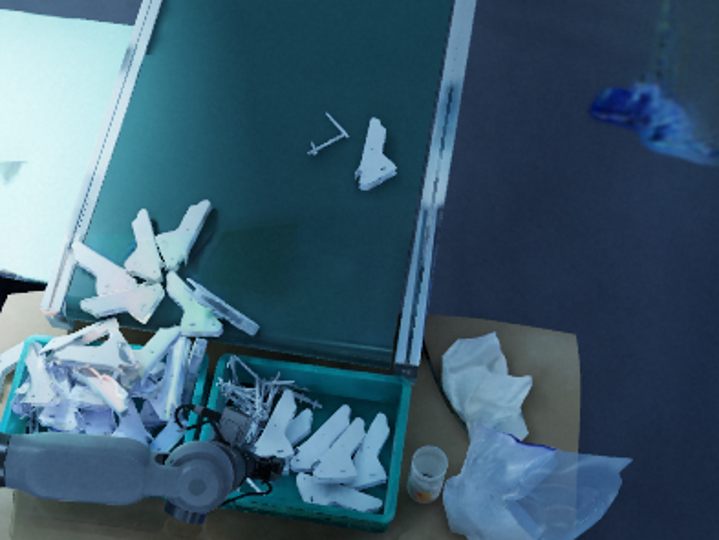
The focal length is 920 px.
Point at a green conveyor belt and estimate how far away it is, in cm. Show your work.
Position in the image: (350, 0)
Edge pixels: (155, 25), (440, 73)
Size in the image = √((440 − 155)² + (73 − 25)²) = 289 px
True size ≈ 59.8 cm
Distance from the camera = focal length × true size ÷ size in the image = 920 × 59.8 ÷ 289 = 190.4 cm
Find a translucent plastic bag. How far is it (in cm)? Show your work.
Position in the image: (498, 464)
Edge pixels: (461, 470), (585, 530)
Size in the image = √((585 − 461)² + (530 − 470)²) = 138 px
True size ≈ 21.2 cm
Distance from the camera = focal length × true size ÷ size in the image = 920 × 21.2 ÷ 138 = 141.3 cm
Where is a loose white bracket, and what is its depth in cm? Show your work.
Position in the image: (134, 297)
Edge pixels: (96, 317), (162, 297)
Size in the image = √((162 − 96)² + (317 − 297)²) = 69 px
True size ≈ 12.7 cm
Distance from the camera = focal length × true size ÷ size in the image = 920 × 12.7 ÷ 69 = 169.3 cm
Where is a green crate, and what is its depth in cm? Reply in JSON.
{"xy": [337, 385], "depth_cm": 164.4}
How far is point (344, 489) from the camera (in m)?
1.571
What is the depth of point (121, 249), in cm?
172.0
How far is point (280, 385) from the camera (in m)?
1.664
